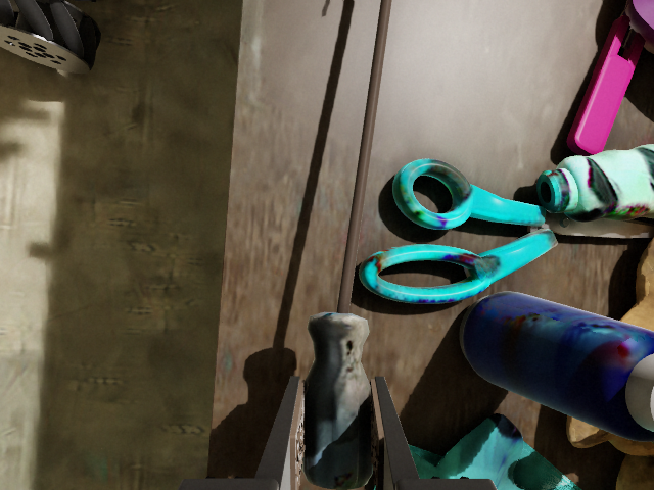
### Depth to pixel (x=141, y=452), please. Give it in inches.
39.8 inches

### Are the camera and pixel (x=334, y=133) separated by more than 30 inches? (Y/N)
N

### The navy blue thread spool located at (x=561, y=355) nearer to the lens than the teal handled scissors located at (x=510, y=210)? (Y/N)
Y

### How far is pixel (x=221, y=223) from me, looking through this camera? Give it in inches.
41.0 inches

### So how far away from us is pixel (x=483, y=88) in this picture? Give it in inches.
11.0 inches

### how far away is the navy blue thread spool located at (x=561, y=355) from the teal handled scissors located at (x=510, y=210)
Give it in inches.
3.7 inches

### What's the camera's distance to pixel (x=2, y=196)? Give it in inches.
38.1 inches

